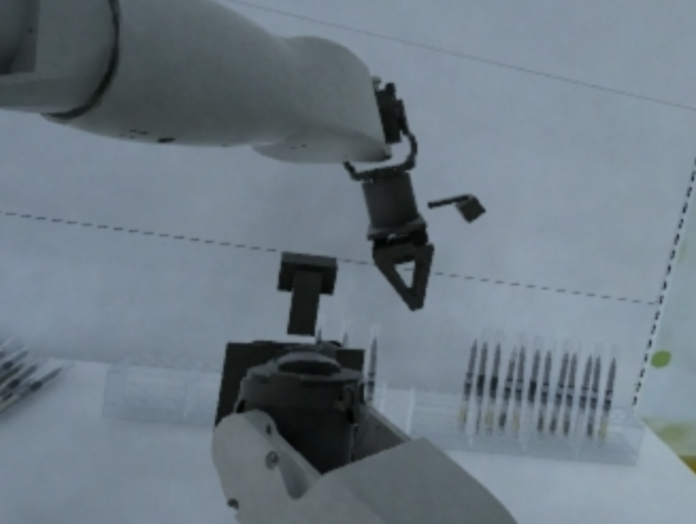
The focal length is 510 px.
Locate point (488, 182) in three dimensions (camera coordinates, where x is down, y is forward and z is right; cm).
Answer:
(-11.4, 68.9, 20.4)

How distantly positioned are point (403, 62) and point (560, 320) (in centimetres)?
44.0

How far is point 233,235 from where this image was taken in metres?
0.727

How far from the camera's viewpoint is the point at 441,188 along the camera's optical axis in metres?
0.695

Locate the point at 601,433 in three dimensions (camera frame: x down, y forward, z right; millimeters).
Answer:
(231, 639, 344)

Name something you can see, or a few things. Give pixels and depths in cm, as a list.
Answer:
- pen rack [120,388]: 67.1 cm
- clear pen holder [567,452]: 62.6 cm

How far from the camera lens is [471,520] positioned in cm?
23.8

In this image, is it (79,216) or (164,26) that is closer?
(164,26)

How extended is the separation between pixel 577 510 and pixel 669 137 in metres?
0.520

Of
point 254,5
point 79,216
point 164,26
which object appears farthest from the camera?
point 79,216

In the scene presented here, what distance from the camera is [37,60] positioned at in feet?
0.897

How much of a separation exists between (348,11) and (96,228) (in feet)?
1.369

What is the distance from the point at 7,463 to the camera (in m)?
0.561

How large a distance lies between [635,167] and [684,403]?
19.87 inches

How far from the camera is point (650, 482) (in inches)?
22.67

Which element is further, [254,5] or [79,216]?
[79,216]

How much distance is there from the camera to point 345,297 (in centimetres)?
74.1

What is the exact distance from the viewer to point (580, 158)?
672mm
